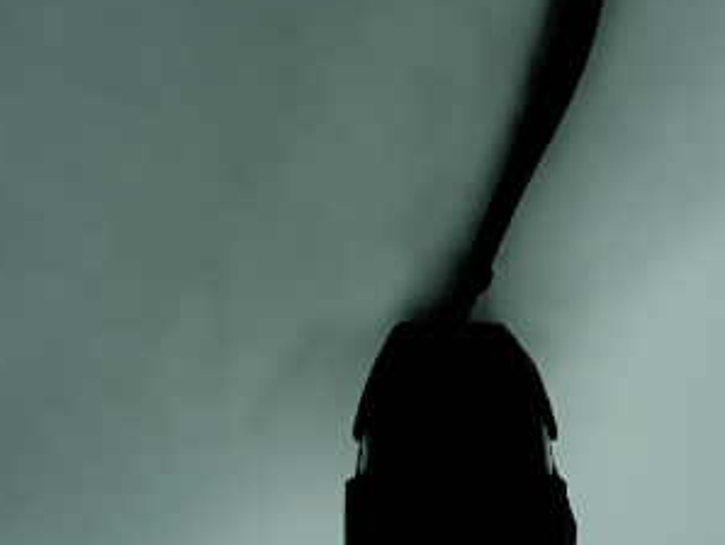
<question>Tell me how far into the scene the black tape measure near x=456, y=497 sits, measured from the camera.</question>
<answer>Somewhere near 8.3 cm.</answer>
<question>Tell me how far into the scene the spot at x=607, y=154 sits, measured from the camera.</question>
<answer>Somewhere near 14.0 cm.</answer>
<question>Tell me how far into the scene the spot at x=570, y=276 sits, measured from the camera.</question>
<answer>Somewhere near 14.7 cm.</answer>
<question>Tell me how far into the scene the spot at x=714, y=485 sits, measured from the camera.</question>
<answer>Somewhere near 14.8 cm.</answer>
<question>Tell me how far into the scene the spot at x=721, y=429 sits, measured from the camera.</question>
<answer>Somewhere near 14.5 cm.</answer>
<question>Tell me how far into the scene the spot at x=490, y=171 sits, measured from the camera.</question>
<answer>Somewhere near 14.7 cm.</answer>
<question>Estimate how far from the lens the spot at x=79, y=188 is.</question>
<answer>That's 16.9 cm.</answer>
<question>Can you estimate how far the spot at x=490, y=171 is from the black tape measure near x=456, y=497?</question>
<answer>Around 9.7 cm, point to point.</answer>
